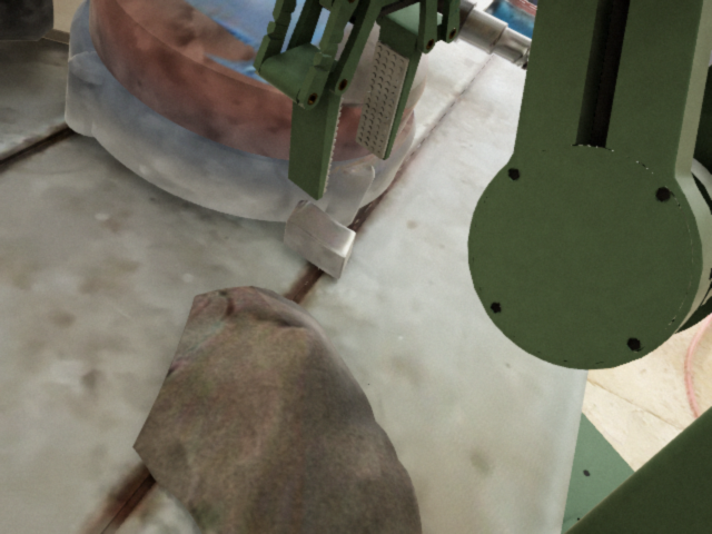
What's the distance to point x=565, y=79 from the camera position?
around 185 millimetres
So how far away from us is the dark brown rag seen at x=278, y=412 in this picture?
around 312 millimetres
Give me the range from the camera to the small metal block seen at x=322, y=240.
around 404 millimetres
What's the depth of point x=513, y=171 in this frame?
around 198 millimetres
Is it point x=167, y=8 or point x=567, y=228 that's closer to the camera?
point x=567, y=228
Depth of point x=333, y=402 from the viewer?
around 330 millimetres
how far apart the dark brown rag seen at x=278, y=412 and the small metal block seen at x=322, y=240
around 127 millimetres
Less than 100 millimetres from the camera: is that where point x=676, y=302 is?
no
